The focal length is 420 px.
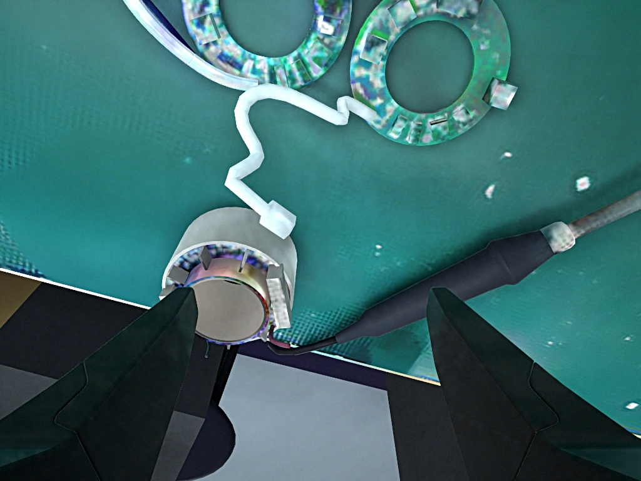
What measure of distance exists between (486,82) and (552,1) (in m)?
0.032

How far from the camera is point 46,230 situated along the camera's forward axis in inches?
7.84

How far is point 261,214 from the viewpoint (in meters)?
0.133

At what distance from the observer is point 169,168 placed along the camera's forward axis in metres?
0.182

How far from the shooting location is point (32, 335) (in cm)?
27.5

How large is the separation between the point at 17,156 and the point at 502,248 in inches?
8.31

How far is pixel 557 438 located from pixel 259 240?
0.421ft

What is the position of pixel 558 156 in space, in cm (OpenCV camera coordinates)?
(9.9, -3.5, 17.7)

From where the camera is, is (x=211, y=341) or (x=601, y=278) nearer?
(x=211, y=341)

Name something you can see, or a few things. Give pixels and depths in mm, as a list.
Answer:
- black soldering iron (504, 258): 183 mm
- green ring board (491, 22): 149 mm

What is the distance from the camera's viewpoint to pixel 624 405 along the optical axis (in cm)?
26.5

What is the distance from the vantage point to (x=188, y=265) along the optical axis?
176 millimetres

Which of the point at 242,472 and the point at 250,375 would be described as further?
the point at 242,472

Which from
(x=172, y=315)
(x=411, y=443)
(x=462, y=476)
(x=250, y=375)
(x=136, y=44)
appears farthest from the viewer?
(x=250, y=375)

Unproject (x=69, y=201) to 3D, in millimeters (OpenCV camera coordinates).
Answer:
(-113, -18, 191)

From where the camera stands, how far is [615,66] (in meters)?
0.158

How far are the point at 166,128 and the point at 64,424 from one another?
12.9 centimetres

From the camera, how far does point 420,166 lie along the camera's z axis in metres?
0.180
